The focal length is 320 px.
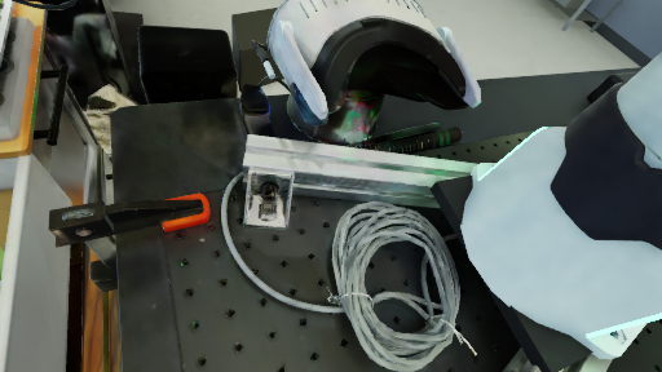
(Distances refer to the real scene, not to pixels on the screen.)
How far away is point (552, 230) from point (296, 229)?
0.200m

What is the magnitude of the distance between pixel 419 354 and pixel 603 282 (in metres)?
0.136

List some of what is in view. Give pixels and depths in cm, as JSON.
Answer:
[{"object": "grey cable", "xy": [318, 309], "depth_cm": 25.5}, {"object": "dark rod", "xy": [404, 133], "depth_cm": 41.5}]

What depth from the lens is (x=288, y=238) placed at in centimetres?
29.1

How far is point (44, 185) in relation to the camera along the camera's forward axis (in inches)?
19.36

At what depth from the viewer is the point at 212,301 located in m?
0.246

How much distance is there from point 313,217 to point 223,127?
0.511 ft

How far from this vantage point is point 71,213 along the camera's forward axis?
0.746 feet

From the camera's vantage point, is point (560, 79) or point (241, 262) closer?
point (241, 262)

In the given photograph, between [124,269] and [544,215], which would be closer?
[544,215]

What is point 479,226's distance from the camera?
0.266 m

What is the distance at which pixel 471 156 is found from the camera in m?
0.414

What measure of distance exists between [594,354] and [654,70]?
8.14 inches

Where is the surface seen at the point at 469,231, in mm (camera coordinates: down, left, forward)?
(40, -120, 273)

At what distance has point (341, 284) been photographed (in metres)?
0.258

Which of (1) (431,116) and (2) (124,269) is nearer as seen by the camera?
(2) (124,269)

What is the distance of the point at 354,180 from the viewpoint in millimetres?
300

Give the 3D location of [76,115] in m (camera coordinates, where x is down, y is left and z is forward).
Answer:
(-0.176, 0.636, 0.793)
